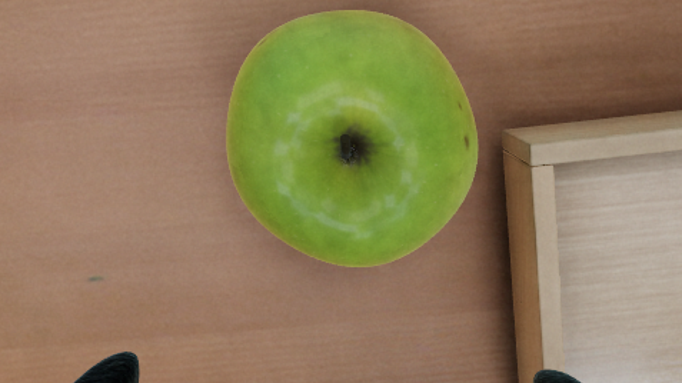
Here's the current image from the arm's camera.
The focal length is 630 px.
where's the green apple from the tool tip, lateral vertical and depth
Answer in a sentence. In gripper coordinates, the offset from the fingertips to the green apple is 0.4 cm to the right, 5.3 cm up and 4.1 cm forward.
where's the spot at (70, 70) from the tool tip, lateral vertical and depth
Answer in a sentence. In gripper coordinates, the offset from the fingertips to the spot at (70, 70) is 9.9 cm to the left, 5.5 cm up and 11.4 cm forward.
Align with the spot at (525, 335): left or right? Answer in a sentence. With the gripper as reference, the spot at (525, 335) sits to the right.
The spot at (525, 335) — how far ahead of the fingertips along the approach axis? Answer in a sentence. Looking down the gripper's axis, the fingertips are behind the spot at (525, 335) by 9.7 cm.
